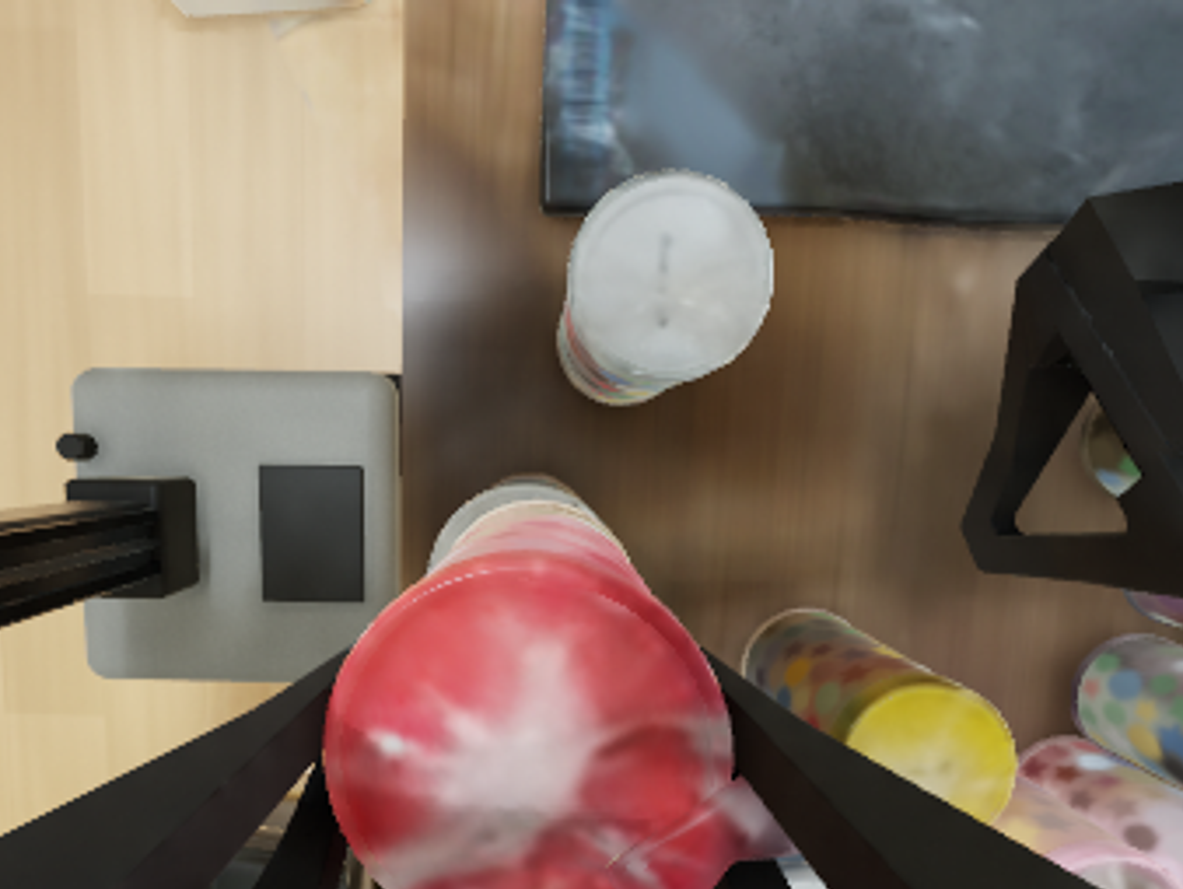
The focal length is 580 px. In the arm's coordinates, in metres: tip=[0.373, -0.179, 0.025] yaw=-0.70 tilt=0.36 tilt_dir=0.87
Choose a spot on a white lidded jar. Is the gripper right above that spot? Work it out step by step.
White lidded jar: pixel (1149, 684)
Where the gripper would land: (532, 589)
Error right in the image ≈ 0.275 m
Error up in the image ≈ -0.057 m
Image right, in the arm's axes = (cos(yaw), sin(yaw)) = (cos(-0.70), sin(-0.70)) = (0.765, -0.644)
Image up, in the arm's axes = (-sin(yaw), cos(yaw)) = (0.644, 0.765)
Move = error right × image right + error up × image up = 0.275 × (0.765, -0.644) + (-0.057) × (0.644, 0.765) = (0.174, -0.221) m
Target = tip + move = (0.373, -0.179) + (0.174, -0.221) = (0.547, -0.400) m
Distance to move = √(0.174² + (-0.221)²) = 0.281 m
Lined up (within 0.02 m)? 0.281 ≥ 0.02, so no
